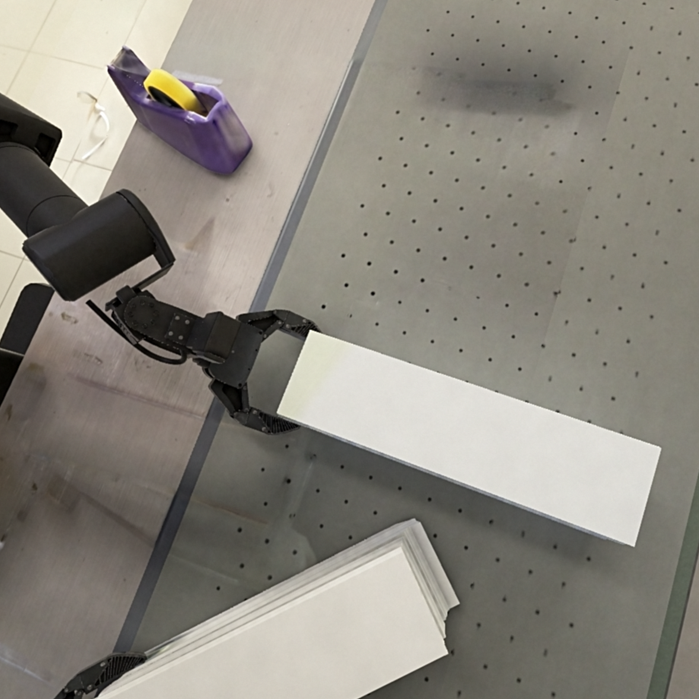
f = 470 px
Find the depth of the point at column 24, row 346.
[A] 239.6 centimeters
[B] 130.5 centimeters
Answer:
[B]
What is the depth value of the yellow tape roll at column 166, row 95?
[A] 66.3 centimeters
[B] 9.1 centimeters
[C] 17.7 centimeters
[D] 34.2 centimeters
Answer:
[A]
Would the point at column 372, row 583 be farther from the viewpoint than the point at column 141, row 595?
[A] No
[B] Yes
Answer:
[A]
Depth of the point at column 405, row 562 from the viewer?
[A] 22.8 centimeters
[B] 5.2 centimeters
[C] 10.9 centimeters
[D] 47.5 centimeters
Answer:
[D]
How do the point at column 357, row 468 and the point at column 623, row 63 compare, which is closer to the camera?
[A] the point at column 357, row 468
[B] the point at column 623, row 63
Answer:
[A]
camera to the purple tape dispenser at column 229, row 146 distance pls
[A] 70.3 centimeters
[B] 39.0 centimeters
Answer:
[A]
